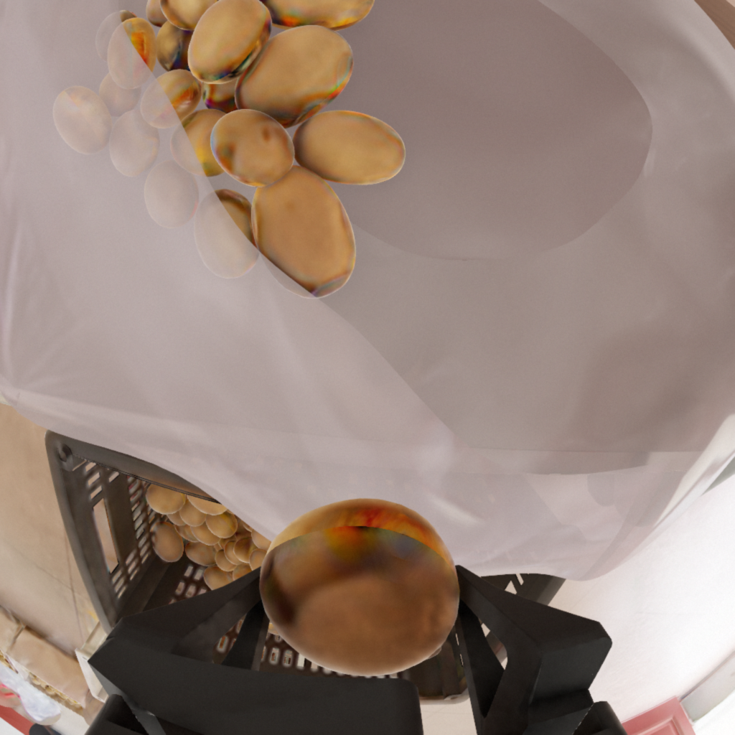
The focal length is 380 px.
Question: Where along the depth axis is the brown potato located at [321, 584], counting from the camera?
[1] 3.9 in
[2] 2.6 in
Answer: 1

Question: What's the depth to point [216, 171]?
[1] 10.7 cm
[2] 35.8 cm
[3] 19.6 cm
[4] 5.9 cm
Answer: 3

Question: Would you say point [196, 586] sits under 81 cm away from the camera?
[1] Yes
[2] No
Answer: 1

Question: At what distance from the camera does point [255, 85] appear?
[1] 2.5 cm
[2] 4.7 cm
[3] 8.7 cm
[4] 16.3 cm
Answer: 4

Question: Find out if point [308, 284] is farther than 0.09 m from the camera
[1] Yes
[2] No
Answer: 1

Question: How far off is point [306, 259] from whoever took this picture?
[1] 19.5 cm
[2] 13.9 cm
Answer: 1

